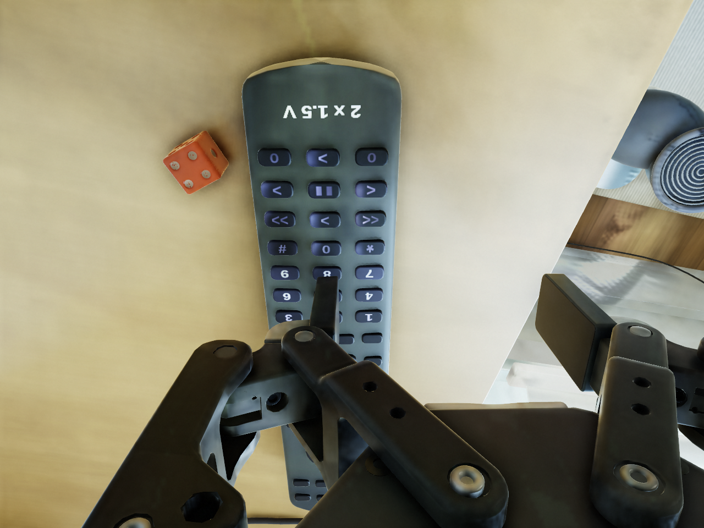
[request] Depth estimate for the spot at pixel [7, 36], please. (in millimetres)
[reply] 149 millimetres
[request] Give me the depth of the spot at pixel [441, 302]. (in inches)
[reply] 8.1 inches
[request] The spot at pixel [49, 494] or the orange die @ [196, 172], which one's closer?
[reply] the orange die @ [196, 172]
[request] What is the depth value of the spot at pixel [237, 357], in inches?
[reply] 4.3 inches
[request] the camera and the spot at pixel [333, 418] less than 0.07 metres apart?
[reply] no
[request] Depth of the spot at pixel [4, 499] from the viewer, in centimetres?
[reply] 27.9 centimetres
